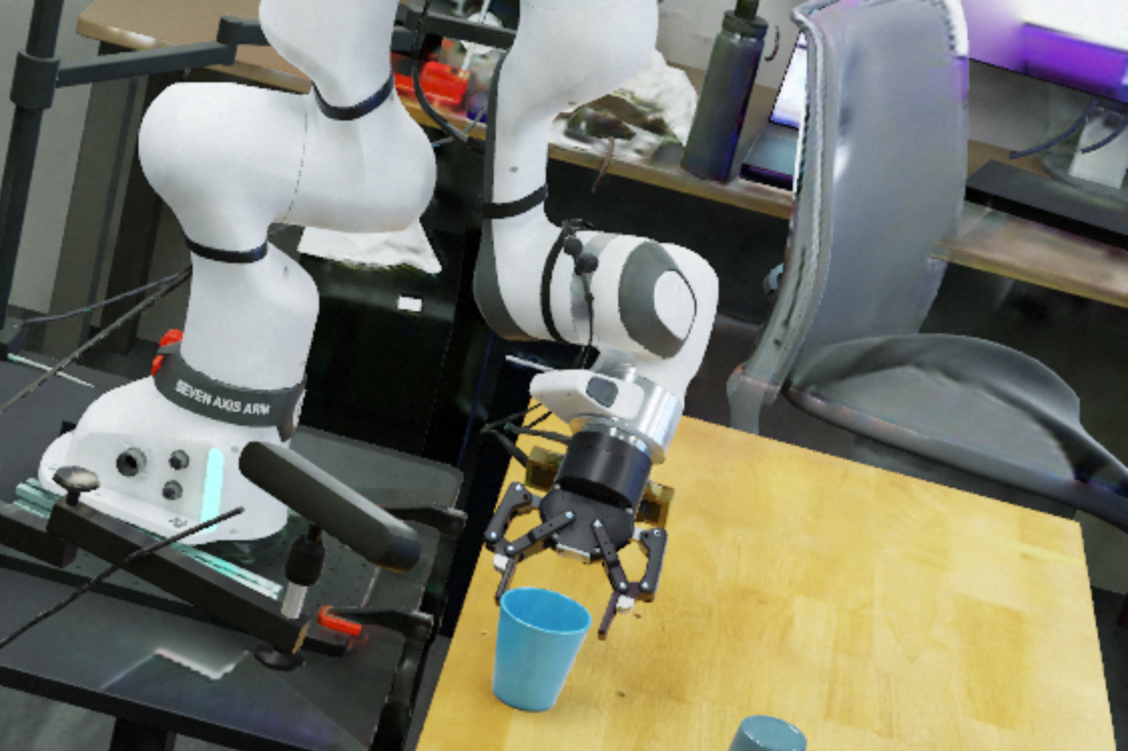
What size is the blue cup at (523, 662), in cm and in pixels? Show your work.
Real span ~ 10.4 cm
Edges: (506, 704), (553, 592)
Span in pixels = sqrt((553 - 506)**2 + (704 - 592)**2) = 121 px
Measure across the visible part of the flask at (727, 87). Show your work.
Real span ~ 7.0 cm
Edges: (702, 81), (750, 94)
Span in pixels = sqrt((750 - 702)**2 + (94 - 81)**2) = 50 px
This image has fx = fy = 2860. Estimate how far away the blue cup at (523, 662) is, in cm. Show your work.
Depth = focal length * real span / span in pixels = 2860 * 10.4 / 121 = 245.8 cm
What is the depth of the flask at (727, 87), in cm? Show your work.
Depth = focal length * real span / span in pixels = 2860 * 7.0 / 50 = 400.4 cm
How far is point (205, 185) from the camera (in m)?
2.389
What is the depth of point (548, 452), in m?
2.515
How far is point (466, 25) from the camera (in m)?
3.133
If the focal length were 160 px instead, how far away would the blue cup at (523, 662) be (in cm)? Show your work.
Depth = focal length * real span / span in pixels = 160 * 10.4 / 121 = 13.8 cm
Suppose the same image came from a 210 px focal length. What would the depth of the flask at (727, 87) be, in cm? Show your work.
Depth = focal length * real span / span in pixels = 210 * 7.0 / 50 = 29.4 cm
